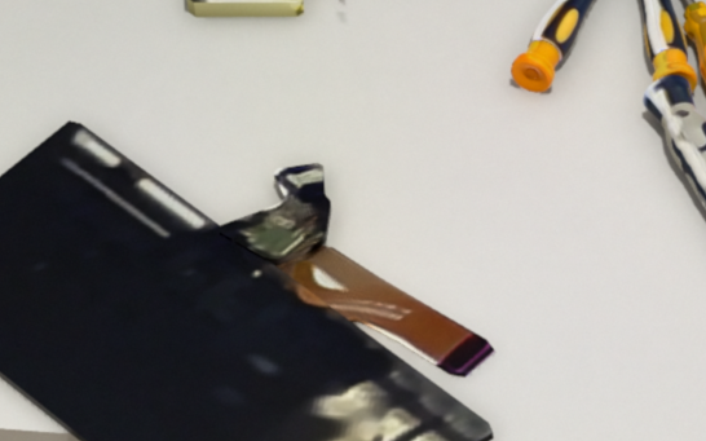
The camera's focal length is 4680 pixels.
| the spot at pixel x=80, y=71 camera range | 6.7 ft |
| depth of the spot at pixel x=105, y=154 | 6.6 ft |
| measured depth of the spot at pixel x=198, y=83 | 6.7 ft |
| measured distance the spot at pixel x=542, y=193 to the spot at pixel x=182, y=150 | 0.5 ft |
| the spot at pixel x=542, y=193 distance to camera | 6.5 ft |
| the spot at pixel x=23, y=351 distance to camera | 6.3 ft |
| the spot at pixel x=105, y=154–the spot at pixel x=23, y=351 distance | 0.4 ft |
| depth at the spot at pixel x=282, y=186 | 6.5 ft |
